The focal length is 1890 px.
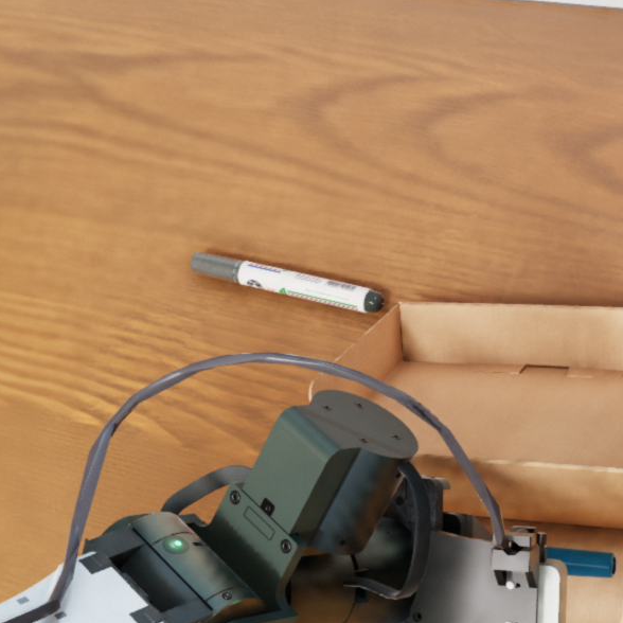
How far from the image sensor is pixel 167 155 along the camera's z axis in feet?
4.362

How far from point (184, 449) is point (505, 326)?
229 mm

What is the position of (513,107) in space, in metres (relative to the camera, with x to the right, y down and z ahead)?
(0.133, -0.134, 1.240)

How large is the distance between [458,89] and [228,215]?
0.178m

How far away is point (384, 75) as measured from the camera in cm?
128.9

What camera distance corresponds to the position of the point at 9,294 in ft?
4.366

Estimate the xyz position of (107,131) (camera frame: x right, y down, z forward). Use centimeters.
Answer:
(-14.7, -12.9, 135.8)

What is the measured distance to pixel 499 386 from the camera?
44.39 inches

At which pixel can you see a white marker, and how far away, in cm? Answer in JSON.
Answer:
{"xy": [272, 279], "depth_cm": 123.5}

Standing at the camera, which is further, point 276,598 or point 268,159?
point 268,159

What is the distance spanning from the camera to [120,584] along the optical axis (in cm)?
84.4

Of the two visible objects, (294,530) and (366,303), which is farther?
(366,303)

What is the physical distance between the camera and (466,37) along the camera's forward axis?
127.6cm

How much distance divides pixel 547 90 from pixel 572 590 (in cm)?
34.0

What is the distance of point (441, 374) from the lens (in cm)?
115.6

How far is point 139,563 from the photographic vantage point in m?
0.866

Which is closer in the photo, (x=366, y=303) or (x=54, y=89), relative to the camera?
(x=366, y=303)

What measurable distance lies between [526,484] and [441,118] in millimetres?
305
